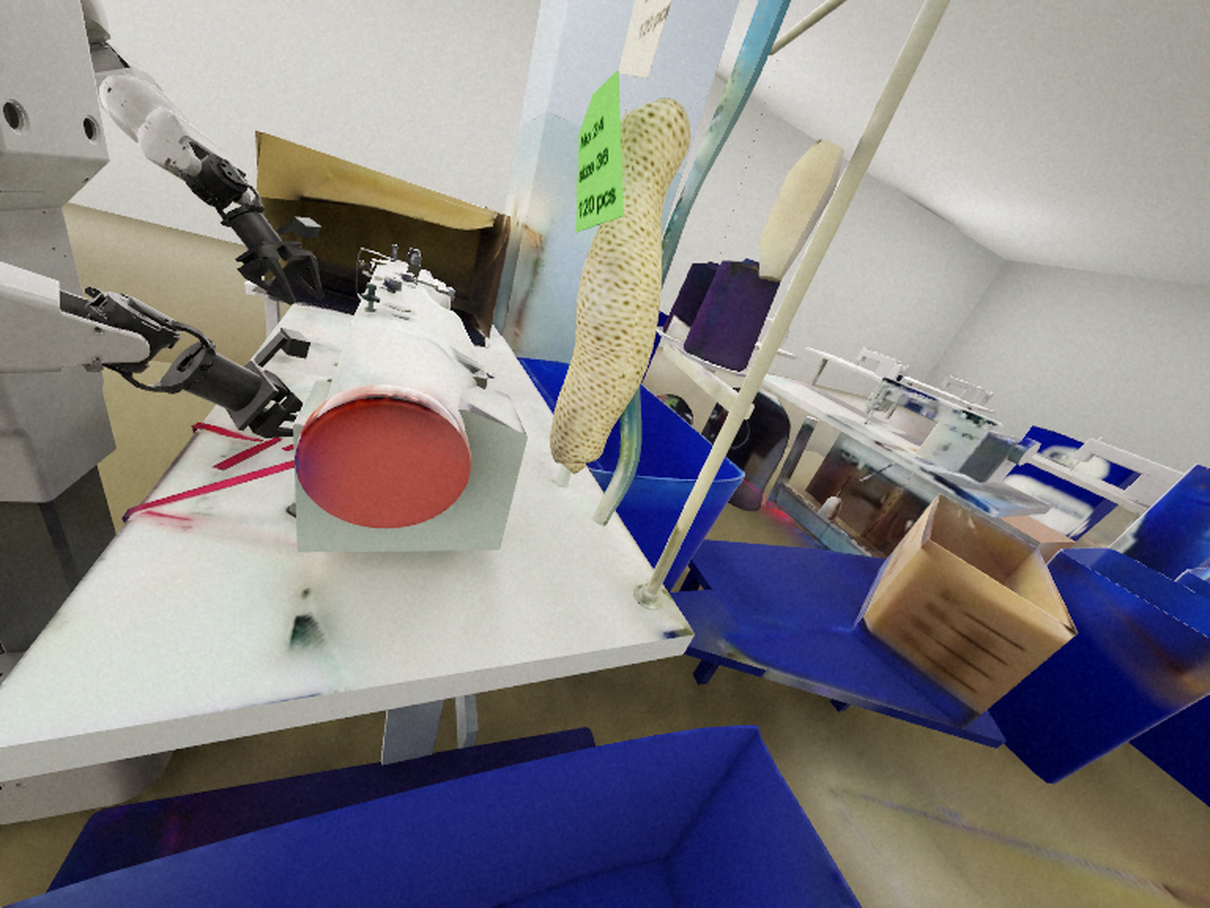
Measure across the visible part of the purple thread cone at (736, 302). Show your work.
Physical size ≈ 12.5 cm
Endpoints: (712, 364), (753, 260)
Size in the image = √((753 - 712)² + (364 - 260)²) = 112 px
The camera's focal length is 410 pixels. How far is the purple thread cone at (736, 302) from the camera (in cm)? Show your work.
Distance = focal length × physical size / size in the image = 410 × 12.5 / 112 = 45.8 cm
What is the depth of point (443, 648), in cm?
42.2
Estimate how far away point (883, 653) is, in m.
1.199
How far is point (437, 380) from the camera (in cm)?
40.8
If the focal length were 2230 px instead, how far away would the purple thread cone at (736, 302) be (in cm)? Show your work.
Distance = focal length × physical size / size in the image = 2230 × 12.5 / 112 = 248.9 cm
